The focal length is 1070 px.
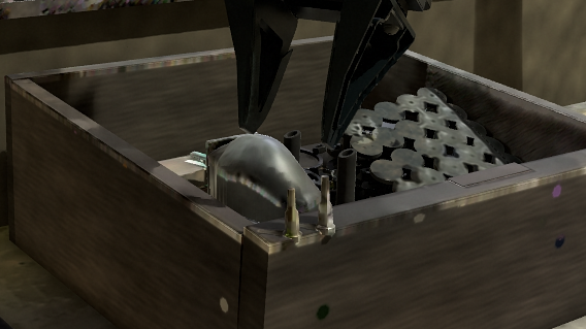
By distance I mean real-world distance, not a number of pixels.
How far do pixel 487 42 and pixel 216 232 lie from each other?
575 millimetres

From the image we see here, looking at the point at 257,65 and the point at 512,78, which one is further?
the point at 512,78

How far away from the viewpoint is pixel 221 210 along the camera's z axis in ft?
1.673

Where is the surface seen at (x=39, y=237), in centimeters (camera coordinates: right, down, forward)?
(-16.2, 4.7, 68.3)

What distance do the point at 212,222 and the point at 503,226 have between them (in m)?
0.162

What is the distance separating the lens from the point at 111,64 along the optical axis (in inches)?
28.61

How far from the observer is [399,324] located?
0.540m

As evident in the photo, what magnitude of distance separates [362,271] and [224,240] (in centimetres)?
6.8

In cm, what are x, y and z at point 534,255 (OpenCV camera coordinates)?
(13.4, 5.0, 59.0)

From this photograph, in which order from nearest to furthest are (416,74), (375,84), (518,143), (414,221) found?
(414,221) < (375,84) < (518,143) < (416,74)

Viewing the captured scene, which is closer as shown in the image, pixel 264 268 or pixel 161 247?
pixel 264 268

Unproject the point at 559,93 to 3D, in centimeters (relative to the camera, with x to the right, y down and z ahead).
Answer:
(27.7, -7.4, 110.2)

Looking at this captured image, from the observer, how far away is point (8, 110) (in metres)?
0.691

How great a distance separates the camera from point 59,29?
0.739m

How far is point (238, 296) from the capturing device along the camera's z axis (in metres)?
0.497

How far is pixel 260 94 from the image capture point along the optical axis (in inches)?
22.24

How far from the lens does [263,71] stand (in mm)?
573

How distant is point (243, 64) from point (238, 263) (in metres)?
0.111

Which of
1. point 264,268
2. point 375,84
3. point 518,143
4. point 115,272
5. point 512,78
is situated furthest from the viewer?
point 512,78

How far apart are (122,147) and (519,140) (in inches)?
11.31

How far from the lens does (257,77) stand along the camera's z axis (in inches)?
21.66

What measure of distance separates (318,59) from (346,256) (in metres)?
0.354

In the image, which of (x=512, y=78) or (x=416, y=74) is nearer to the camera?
(x=416, y=74)
